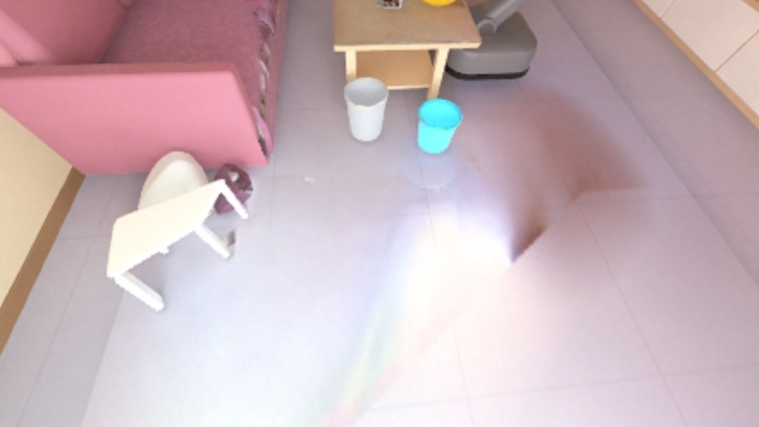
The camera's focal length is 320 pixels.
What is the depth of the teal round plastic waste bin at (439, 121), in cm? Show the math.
Real size ≈ 29.3 cm
Opposite edges: (440, 98), (440, 151)
Apparent size = 151 - 98 = 53 px
Depth = focal length * real size / apparent size = 320 * 29.3 / 53 = 176.9 cm
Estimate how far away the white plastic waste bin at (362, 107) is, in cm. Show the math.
Real size ≈ 34.7 cm
Opposite edges: (366, 77), (366, 140)
Apparent size = 140 - 77 = 63 px
Depth = focal length * real size / apparent size = 320 * 34.7 / 63 = 176.3 cm
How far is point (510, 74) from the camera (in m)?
2.17
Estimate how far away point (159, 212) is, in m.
1.26
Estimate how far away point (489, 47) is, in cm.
203.2
